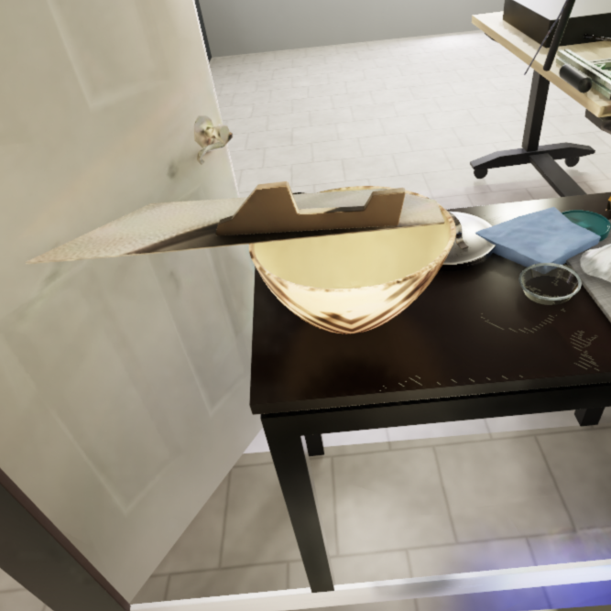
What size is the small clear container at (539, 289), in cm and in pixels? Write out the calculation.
True span ≈ 9.5 cm
Edge pixels: (519, 283), (581, 283)
Span in pixels = 581 − 519 = 62 px
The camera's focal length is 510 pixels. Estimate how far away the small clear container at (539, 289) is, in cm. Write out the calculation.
Depth = focal length × true span / span in pixels = 510 × 9.5 / 62 = 78.1 cm
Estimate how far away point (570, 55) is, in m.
1.684
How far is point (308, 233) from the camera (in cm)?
73.7
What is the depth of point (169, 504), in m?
1.283
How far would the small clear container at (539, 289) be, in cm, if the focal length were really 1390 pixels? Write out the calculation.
Depth = focal length × true span / span in pixels = 1390 × 9.5 / 62 = 213.0 cm
